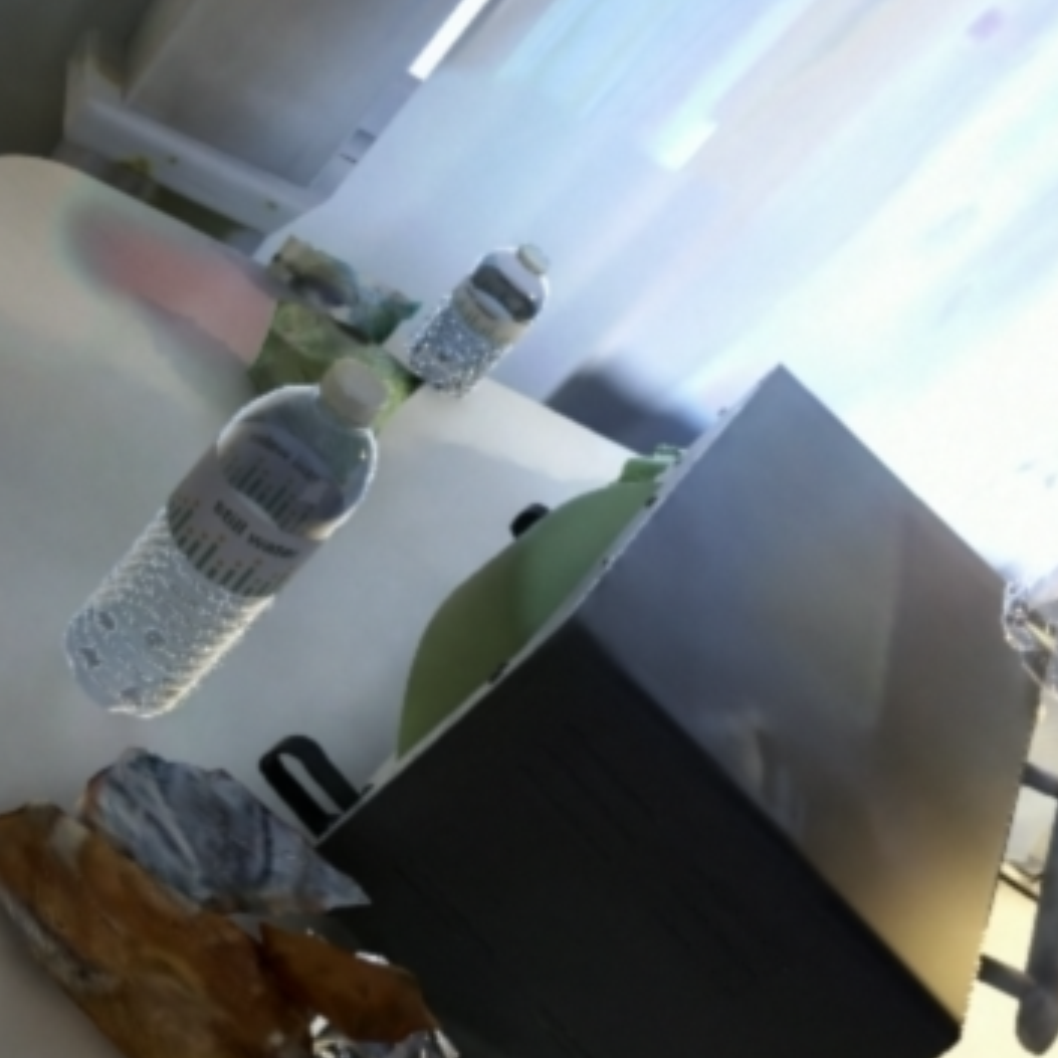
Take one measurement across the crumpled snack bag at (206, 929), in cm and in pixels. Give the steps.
Actual size ≈ 10.8 cm
Edge pixels: (85, 1015), (316, 851)
Size in the image = sqrt((316 - 85)^2 + (1015 - 851)^2) = 283 px
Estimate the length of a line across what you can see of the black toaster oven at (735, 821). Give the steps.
Actual size ≈ 25.7 cm
Edge pixels: (491, 559), (948, 1051)
Size in the image = sqrt((948 - 491)^2 + (1051 - 559)^2) = 672 px
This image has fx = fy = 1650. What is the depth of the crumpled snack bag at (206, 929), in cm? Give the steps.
Depth = focal length * actual size / size in the image = 1650 * 10.8 / 283 = 63.0 cm
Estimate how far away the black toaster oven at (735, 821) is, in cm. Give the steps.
Depth = focal length * actual size / size in the image = 1650 * 25.7 / 672 = 63.1 cm
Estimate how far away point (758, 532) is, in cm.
73.8
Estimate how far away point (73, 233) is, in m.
0.96
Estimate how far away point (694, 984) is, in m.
0.62
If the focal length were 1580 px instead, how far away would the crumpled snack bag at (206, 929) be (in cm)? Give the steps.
Depth = focal length * actual size / size in the image = 1580 * 10.8 / 283 = 60.3 cm
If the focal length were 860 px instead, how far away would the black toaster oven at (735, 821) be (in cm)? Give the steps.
Depth = focal length * actual size / size in the image = 860 * 25.7 / 672 = 32.9 cm
